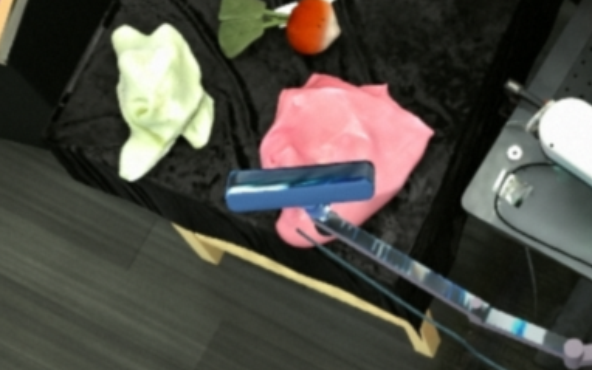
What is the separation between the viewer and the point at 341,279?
255.0 centimetres

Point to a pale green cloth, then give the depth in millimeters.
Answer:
(172, 102), 2450 millimeters

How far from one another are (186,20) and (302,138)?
0.928 ft

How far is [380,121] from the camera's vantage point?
246.1 centimetres

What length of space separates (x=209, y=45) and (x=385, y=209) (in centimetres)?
38.9

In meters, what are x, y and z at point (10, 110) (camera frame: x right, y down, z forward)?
(-0.575, -0.150, 3.342)

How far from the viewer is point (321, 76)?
251.4 cm

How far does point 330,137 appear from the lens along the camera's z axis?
8.090ft

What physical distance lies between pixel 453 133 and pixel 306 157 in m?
0.225

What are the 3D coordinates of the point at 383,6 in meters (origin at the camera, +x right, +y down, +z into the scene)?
(0.136, -0.277, 2.546)

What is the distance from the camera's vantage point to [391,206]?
8.029ft

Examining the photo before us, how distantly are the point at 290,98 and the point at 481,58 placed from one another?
11.72 inches

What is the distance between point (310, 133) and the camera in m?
2.483

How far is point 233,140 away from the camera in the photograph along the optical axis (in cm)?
251.5

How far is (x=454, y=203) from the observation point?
8.509 feet
